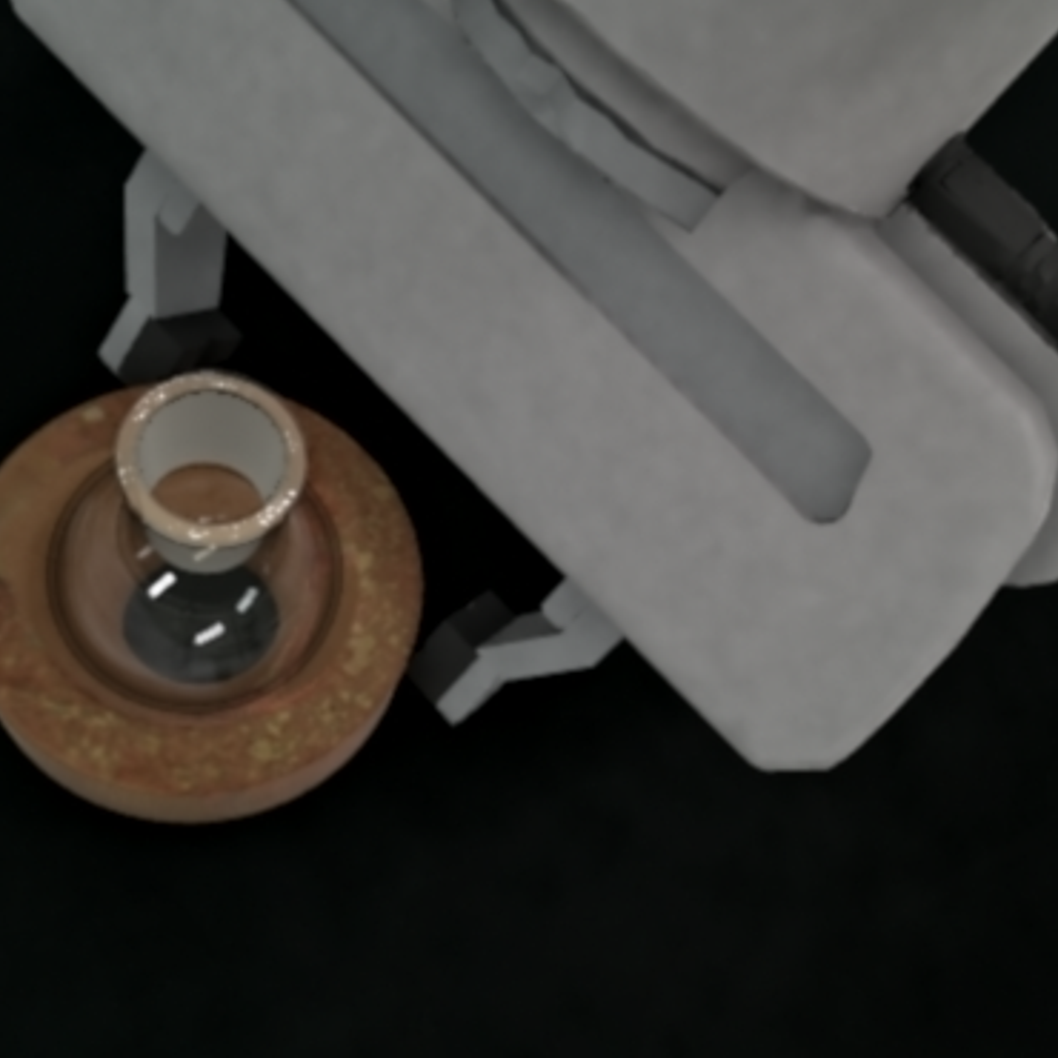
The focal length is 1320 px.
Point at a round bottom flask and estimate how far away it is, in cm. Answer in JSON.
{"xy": [218, 498], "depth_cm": 25.4}
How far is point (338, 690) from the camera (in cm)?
23.5
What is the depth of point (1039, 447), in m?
0.187
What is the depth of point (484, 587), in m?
0.282
